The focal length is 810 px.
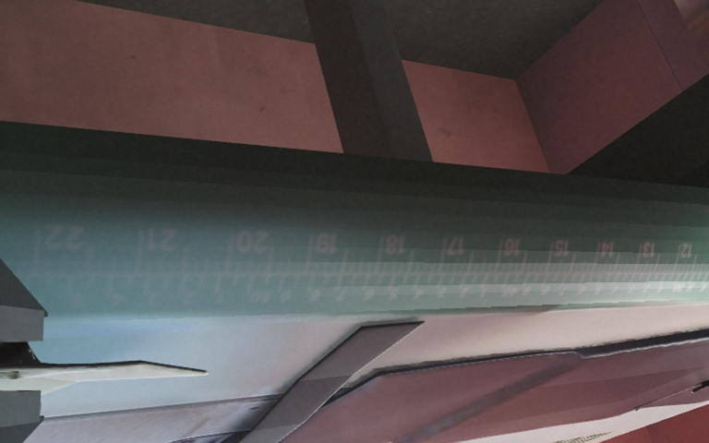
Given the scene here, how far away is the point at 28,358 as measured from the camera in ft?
0.533

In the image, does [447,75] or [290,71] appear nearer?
[290,71]

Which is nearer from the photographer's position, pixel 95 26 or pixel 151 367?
pixel 151 367

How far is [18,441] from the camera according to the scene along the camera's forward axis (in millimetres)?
150

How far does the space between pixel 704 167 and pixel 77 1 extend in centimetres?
95.7

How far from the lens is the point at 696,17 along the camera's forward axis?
1568 mm

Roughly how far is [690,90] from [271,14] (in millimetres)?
917

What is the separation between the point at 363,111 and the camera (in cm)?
63.4

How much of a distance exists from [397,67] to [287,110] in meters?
0.621

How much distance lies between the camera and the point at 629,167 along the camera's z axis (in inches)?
18.54

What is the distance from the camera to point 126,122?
1.086 m

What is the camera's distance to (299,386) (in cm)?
30.5

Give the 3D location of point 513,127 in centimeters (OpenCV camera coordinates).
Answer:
(30.4, -17.9, 154.1)

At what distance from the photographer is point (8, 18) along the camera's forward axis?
1066mm

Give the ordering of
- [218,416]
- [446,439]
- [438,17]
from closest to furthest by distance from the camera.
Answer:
[218,416] → [446,439] → [438,17]

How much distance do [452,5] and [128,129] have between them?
0.590m

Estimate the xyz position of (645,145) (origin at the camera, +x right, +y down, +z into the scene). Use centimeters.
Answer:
(16.7, -4.4, 46.2)

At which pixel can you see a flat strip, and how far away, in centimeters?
(301, 402), 32.4 centimeters
